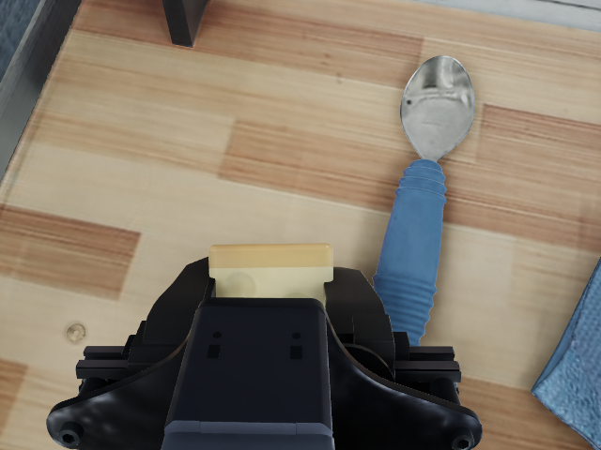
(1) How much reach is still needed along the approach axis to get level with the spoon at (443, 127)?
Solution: Looks like 8.3 cm.
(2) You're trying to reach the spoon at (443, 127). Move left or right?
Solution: It's right for the spoon at (443, 127).
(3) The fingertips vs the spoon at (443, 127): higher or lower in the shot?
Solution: The fingertips are lower in the shot.
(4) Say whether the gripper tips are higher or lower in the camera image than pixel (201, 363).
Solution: In the camera image, the gripper tips appear higher than pixel (201, 363).
